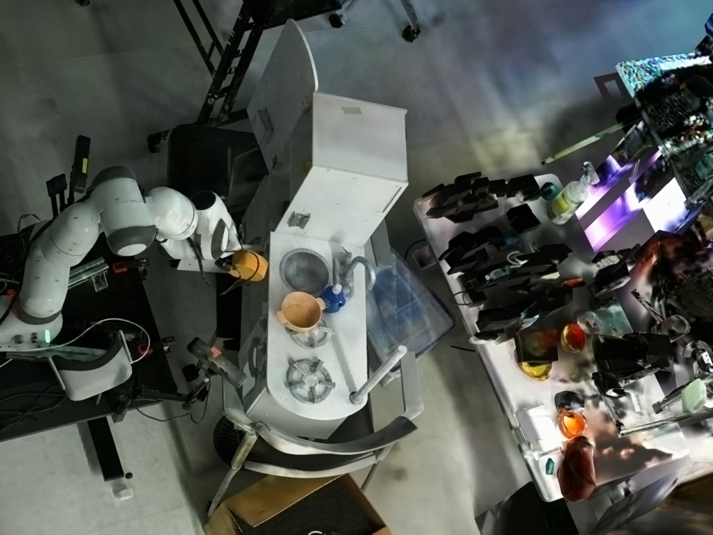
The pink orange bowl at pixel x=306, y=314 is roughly 0.12m across.
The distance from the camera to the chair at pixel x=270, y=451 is 3.79m.
